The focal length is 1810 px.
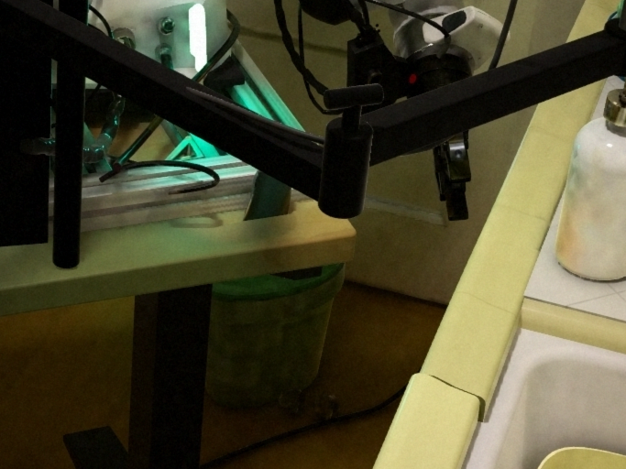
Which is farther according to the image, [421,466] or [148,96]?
[421,466]

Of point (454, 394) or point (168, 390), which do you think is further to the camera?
point (168, 390)

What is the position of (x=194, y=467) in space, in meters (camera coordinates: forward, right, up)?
(2.160, -0.141, -0.278)

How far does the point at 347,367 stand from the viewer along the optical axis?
2.952 metres

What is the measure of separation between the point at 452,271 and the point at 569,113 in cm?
123.5

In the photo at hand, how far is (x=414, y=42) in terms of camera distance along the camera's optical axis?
78.08 inches

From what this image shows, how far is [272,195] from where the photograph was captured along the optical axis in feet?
5.511

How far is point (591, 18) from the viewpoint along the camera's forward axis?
200.9 cm

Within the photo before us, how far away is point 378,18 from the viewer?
2.848 meters

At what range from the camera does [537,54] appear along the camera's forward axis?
42.17 inches

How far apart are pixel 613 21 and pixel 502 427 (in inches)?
17.77

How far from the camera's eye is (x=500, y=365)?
1.502 meters

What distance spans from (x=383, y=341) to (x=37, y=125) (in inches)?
58.60

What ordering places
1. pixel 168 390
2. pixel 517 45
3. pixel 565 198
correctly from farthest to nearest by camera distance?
pixel 517 45
pixel 168 390
pixel 565 198

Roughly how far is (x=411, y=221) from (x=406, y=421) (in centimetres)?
164.3

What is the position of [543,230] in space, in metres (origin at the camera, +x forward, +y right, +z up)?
(1.656, 0.211, 0.004)

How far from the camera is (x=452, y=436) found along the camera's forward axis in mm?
1398
